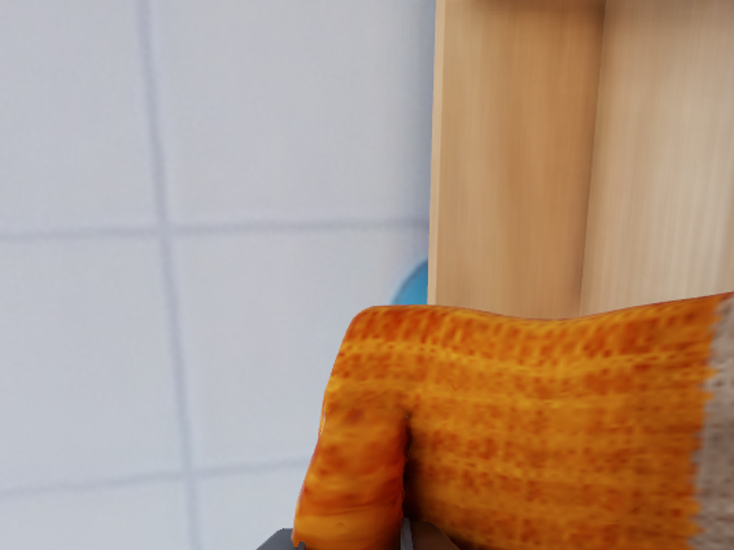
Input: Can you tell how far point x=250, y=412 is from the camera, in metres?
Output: ~0.240 metres.
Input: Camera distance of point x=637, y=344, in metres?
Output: ~0.070 metres.
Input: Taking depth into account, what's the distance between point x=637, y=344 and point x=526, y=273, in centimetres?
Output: ~16.2 centimetres.
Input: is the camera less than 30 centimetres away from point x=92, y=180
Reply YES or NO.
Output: YES.
